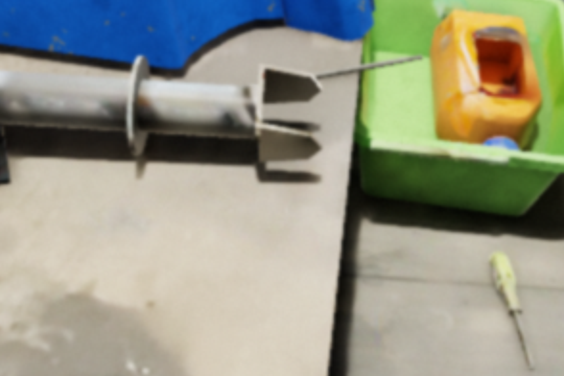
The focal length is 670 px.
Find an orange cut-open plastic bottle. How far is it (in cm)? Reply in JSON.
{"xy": [463, 56], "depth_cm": 70.6}
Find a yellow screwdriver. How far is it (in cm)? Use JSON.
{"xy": [503, 282], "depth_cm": 58.6}
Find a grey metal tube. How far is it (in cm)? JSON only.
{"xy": [206, 116], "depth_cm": 37.2}
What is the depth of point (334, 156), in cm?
40.4
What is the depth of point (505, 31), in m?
0.75
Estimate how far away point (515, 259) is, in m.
0.62
